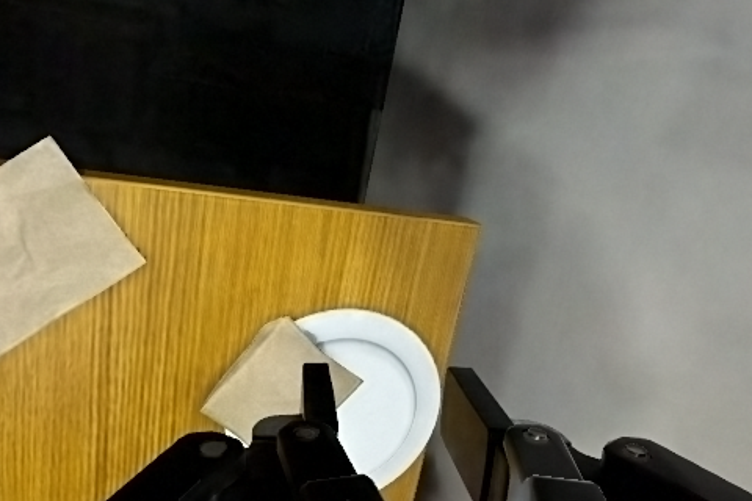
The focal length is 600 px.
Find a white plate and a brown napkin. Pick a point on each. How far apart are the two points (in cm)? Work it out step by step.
White plate: pixel (411, 387), depth ~ 51.1 cm
Brown napkin: pixel (3, 252), depth ~ 40.8 cm
Offset in the image plane ~ 31.1 cm
Depth offset = 51.1 - 40.8 = 10.3 cm
Distance = sqrt(offset in the image plane**2 + depth offset**2) = sqrt(31.1**2 + 10.3**2) = 32.8 cm
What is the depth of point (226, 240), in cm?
44.2
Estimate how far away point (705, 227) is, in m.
0.474
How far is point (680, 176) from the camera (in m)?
0.502
